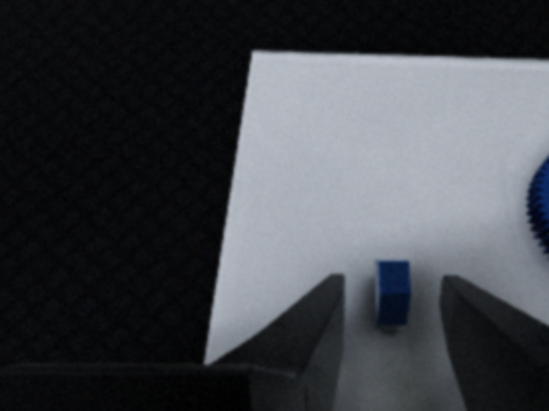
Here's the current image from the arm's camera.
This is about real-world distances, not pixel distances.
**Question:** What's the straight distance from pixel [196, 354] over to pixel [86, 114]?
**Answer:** 11.7 cm

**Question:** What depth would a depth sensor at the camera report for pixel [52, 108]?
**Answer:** 20.5 cm

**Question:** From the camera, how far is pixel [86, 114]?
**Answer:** 20.0 cm

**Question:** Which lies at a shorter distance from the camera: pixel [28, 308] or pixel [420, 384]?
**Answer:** Pixel [420, 384]

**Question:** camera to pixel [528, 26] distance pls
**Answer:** 18.2 cm

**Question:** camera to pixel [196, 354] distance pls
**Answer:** 14.1 cm

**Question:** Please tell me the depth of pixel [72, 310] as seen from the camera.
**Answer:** 15.8 cm

